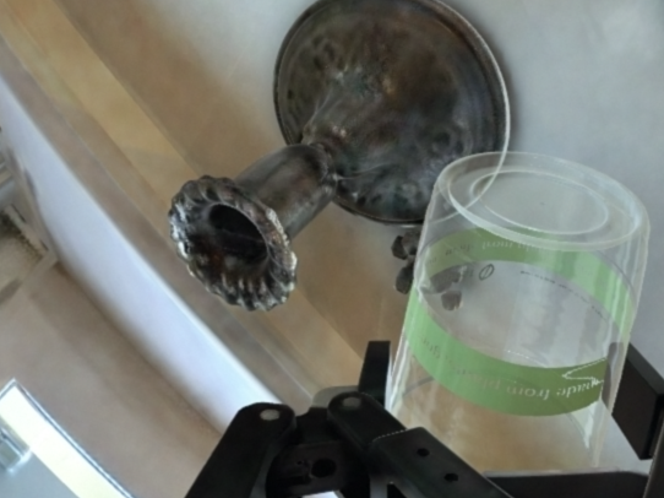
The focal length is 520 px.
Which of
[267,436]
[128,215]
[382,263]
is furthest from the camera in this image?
[382,263]

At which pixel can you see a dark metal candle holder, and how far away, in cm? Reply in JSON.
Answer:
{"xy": [368, 87], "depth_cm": 16.5}

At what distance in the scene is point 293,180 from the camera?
133 mm

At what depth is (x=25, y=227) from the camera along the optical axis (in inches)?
9.90

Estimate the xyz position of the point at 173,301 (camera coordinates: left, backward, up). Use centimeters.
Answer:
(6.5, -20.5, -2.0)

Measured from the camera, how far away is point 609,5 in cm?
12.4

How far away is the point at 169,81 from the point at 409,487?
219 millimetres

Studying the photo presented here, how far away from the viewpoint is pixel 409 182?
7.26 inches

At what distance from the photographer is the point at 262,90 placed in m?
0.211

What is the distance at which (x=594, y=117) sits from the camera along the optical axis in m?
0.145

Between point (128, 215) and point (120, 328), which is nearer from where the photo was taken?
point (128, 215)

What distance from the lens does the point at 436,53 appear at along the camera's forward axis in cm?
15.3

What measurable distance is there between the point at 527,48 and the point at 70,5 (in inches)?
9.42

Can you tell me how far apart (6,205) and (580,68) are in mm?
274

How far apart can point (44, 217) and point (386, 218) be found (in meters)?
0.168

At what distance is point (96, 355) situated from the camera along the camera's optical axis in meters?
0.249

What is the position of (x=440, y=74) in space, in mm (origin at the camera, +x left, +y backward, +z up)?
(-33, -156, 55)

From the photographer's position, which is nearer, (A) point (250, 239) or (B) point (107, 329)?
(A) point (250, 239)
